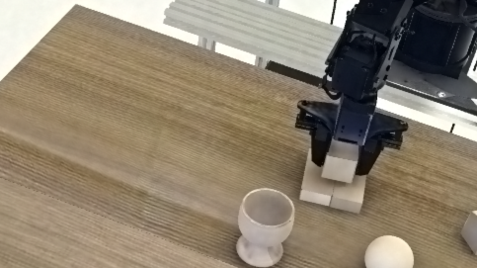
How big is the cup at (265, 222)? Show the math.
True size ≈ 7.1 cm
Endpoints: (258, 266), (271, 189)
Apparent size = √((271 − 258)² + (266 − 189)²) = 78 px
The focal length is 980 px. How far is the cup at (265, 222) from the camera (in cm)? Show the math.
Depth = focal length × true size ÷ apparent size = 980 × 7.1 ÷ 78 = 89.2 cm
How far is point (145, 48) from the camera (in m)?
1.110
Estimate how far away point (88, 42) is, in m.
1.111
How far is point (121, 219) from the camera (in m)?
0.917
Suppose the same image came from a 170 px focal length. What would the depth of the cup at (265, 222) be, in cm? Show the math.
Depth = focal length × true size ÷ apparent size = 170 × 7.1 ÷ 78 = 15.5 cm
